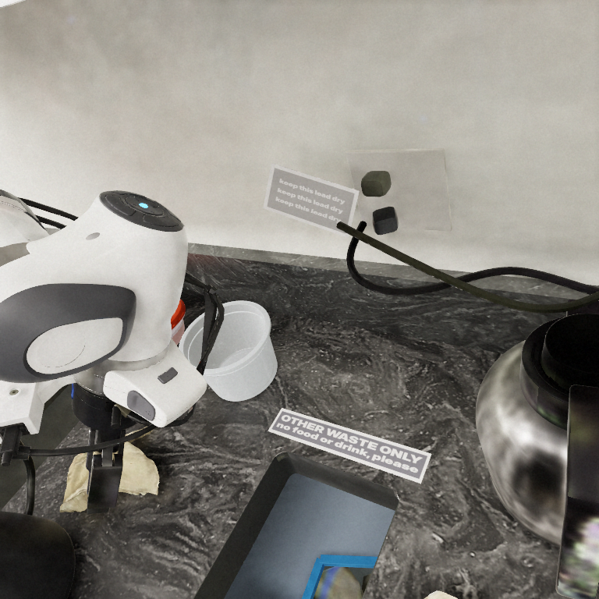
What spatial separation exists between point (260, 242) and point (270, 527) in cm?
43.1

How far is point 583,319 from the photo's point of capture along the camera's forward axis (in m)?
0.342

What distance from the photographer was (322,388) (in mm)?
588

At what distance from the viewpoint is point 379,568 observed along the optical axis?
0.426 metres

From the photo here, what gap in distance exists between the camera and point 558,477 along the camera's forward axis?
0.332 metres

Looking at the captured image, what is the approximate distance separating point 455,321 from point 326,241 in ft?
0.580

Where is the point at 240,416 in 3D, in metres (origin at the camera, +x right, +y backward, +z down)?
(-0.071, -0.592, 0.142)

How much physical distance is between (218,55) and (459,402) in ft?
1.419

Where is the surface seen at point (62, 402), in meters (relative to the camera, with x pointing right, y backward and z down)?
(-0.432, -0.890, 0.186)

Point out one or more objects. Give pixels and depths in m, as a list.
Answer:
- cord (504, 272): 0.461 m

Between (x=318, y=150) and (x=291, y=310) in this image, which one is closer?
(x=318, y=150)

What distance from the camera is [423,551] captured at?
42.6cm

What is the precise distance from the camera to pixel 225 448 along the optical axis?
56.5 cm

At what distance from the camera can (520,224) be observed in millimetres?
455

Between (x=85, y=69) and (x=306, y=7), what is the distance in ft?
1.043

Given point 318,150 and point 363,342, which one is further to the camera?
point 363,342

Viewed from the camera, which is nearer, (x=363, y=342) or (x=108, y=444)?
(x=108, y=444)

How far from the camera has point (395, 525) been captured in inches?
17.66
